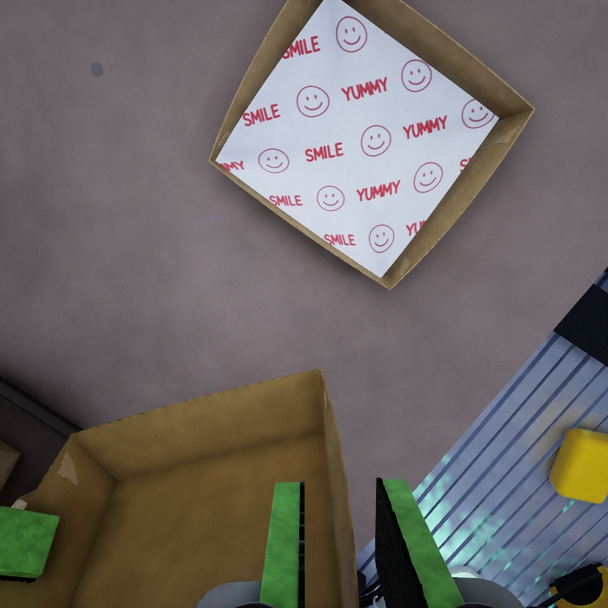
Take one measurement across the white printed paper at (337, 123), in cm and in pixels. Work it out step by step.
Actual size ≈ 12.8 cm
Edge pixels: (270, 74), (441, 199)
Size in the image = √((441 − 270)² + (199 − 74)²) = 212 px
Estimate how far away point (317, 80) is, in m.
0.243
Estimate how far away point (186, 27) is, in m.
0.254
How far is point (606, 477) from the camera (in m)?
0.406
